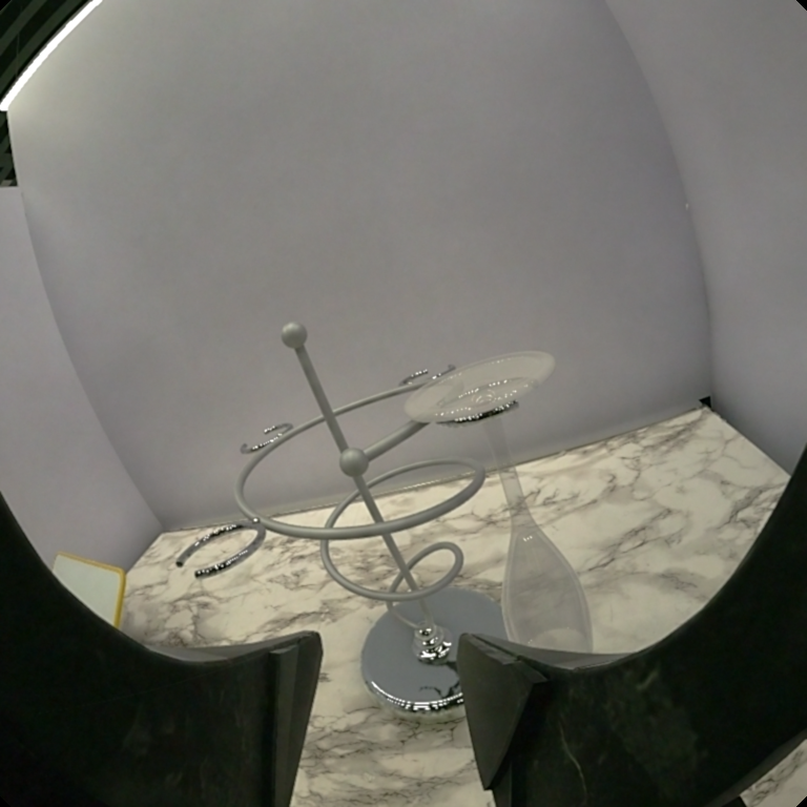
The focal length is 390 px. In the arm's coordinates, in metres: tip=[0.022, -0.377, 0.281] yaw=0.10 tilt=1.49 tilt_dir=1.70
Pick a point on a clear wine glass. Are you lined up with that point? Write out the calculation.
Clear wine glass: pixel (535, 562)
Where the gripper would land, going straight down: (503, 784)
Error right in the image ~ 0.054 m
Error up in the image ~ 0.069 m
Image right, in the arm's axes = (cos(yaw), sin(yaw)) = (cos(0.10), sin(0.10)) = (0.995, 0.100)
Image up, in the arm's axes = (-sin(yaw), cos(yaw)) = (-0.100, 0.995)
Move = error right * image right + error up * image up = 0.054 * (0.995, 0.100) + 0.069 * (-0.100, 0.995) = (0.047, 0.074) m
Target = tip + move = (0.022, -0.377) + (0.047, 0.074) = (0.069, -0.303) m
Distance to move = sqrt(0.047**2 + 0.074**2) = 0.088 m
Lined up (within 0.02 m)? 0.088 >= 0.02, so no
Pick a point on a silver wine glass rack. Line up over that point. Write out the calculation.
Silver wine glass rack: pixel (428, 628)
Where the gripper would land, going straight down: (503, 784)
Error right in the image ~ -0.035 m
Error up in the image ~ 0.132 m
Image right, in the arm's axes = (cos(yaw), sin(yaw)) = (cos(0.10), sin(0.10)) = (0.995, 0.100)
Image up, in the arm's axes = (-sin(yaw), cos(yaw)) = (-0.100, 0.995)
Move = error right * image right + error up * image up = -0.035 * (0.995, 0.100) + 0.132 * (-0.100, 0.995) = (-0.048, 0.128) m
Target = tip + move = (0.022, -0.377) + (-0.048, 0.128) = (-0.026, -0.249) m
Distance to move = sqrt((-0.048)**2 + 0.128**2) = 0.137 m
Lined up before moving (within 0.02 m)? 0.137 >= 0.02, so no
